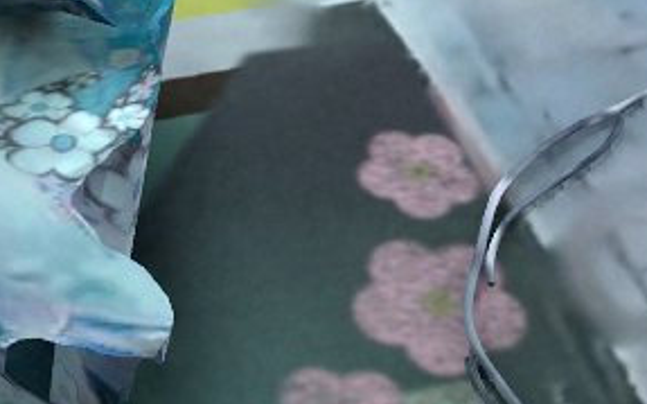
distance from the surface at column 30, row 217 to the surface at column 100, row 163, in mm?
about 20 mm
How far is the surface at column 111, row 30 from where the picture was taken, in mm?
about 317 mm
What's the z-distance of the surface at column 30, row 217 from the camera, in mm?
about 261 mm
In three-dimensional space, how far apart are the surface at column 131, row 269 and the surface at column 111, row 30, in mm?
about 71 mm
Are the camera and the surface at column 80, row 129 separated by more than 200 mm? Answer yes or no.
yes
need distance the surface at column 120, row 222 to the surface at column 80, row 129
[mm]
about 31 mm
